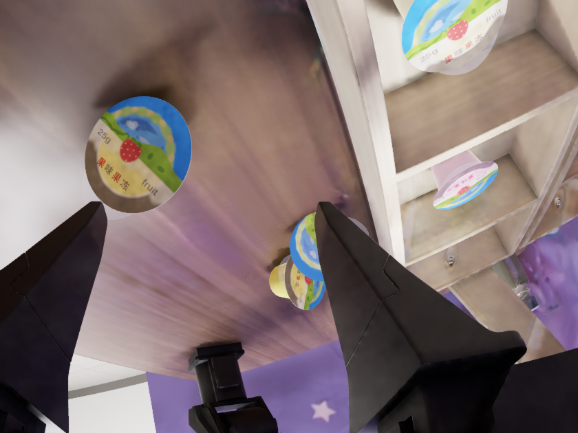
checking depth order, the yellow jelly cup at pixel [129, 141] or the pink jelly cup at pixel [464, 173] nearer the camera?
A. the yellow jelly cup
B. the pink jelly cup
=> A
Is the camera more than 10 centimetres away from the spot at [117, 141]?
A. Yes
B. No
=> A
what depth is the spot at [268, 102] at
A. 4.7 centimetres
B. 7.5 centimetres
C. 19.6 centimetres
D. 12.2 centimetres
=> C
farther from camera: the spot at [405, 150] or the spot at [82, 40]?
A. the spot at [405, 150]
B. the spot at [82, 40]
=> A
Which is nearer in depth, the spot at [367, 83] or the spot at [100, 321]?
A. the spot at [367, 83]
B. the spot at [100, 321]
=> A
